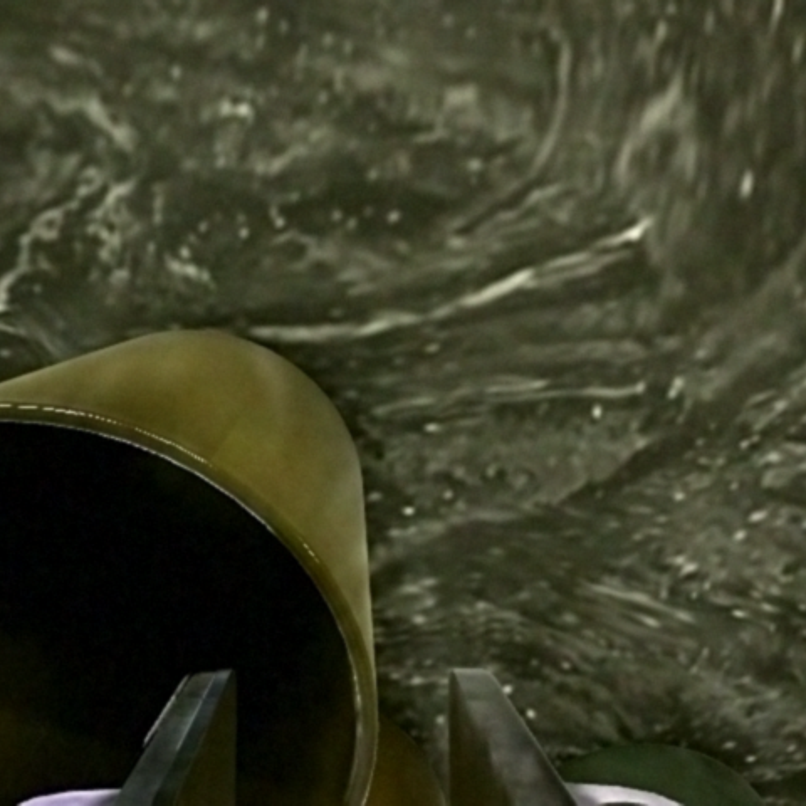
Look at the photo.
left/right + up/down from the tool axis to the surface at (701, 519)
1: 10cm left, then 2cm down
2: 10cm right, then 2cm down
3: 10cm right, then 2cm up
4: 10cm left, then 2cm up
Answer: 3
Give the horizontal offset in the image from the fingertips to the surface at (512, 612).
1: 5cm right
2: 5cm left
Answer: 1
left or right to line up w/ the surface at (805, 26)?
1: left
2: right
Answer: 2
Do the fingers need to come up or go down in the wrist cam's view to aim at the surface at (805, 26)?
1: up
2: down
Answer: 1
After going 20cm forward, am I still short of the surface at (701, 519)?
1: Yes
2: No
Answer: 2
The surface at (805, 26) — how far ahead of the fingertips along the approach axis?
1: 4cm
2: 2cm
Answer: 1
how much further does the gripper need to advance to be level with the surface at (512, 612)
1: 9cm
2: 15cm
Answer: 1
